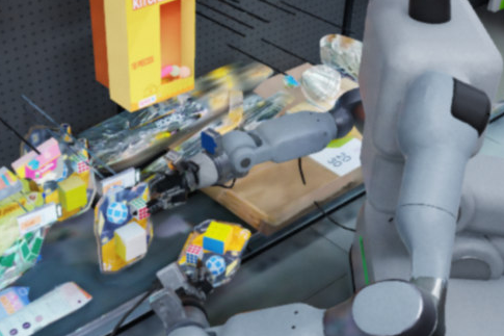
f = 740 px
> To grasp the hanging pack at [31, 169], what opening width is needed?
0.08m
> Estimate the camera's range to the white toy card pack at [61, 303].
1.58m
